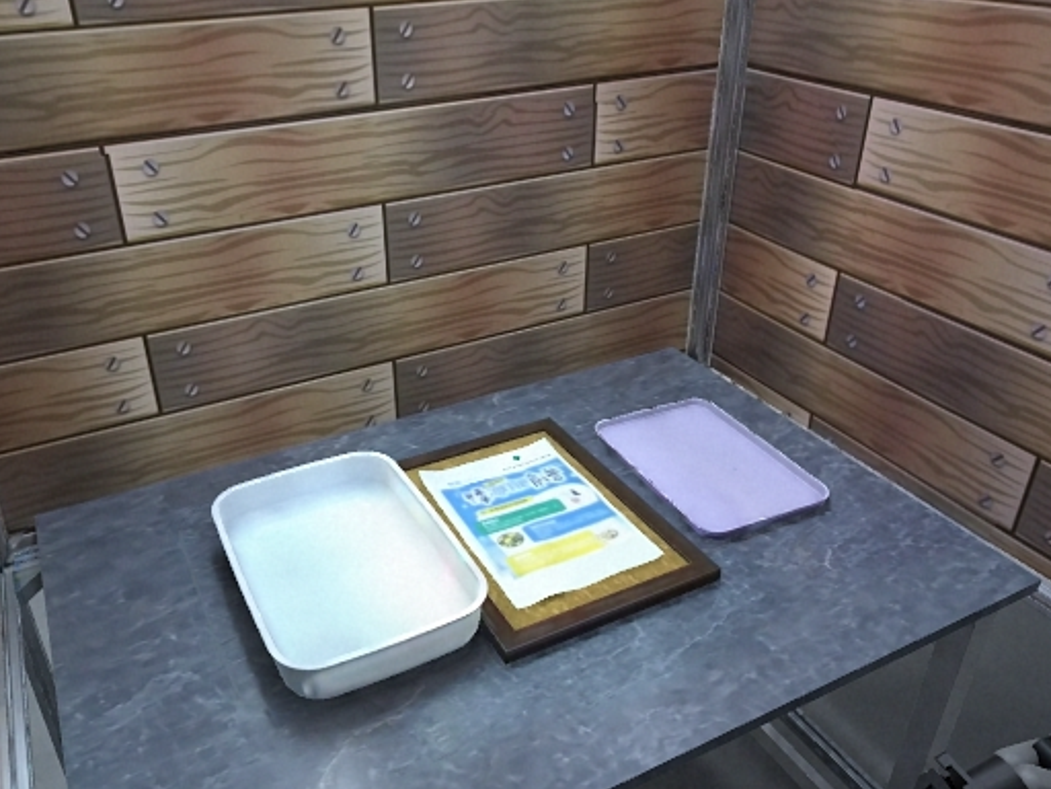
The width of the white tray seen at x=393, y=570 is 25.1cm.
